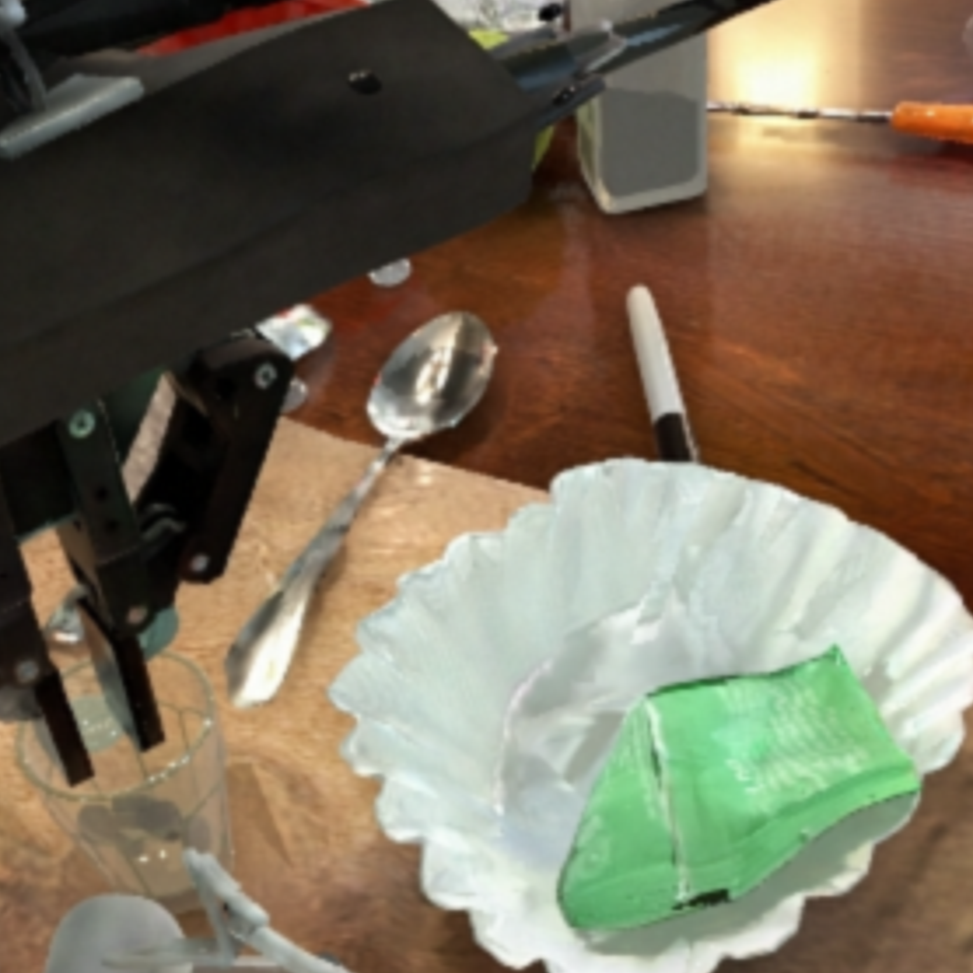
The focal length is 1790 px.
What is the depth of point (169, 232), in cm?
26.9
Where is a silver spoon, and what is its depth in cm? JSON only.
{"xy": [418, 369], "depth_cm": 64.5}
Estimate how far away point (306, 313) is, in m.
0.676
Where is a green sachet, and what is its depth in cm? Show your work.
Pixel: (740, 750)
Opposite edges: (577, 828), (891, 736)
Size in the image = √((891 - 577)² + (828 - 736)²) = 327 px
True size ≈ 7.7 cm
Distance = focal length · true size / size in the image = 1790 · 7.7 / 327 = 42.1 cm
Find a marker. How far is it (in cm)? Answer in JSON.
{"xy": [666, 383], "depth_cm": 59.8}
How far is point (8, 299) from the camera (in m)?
0.262
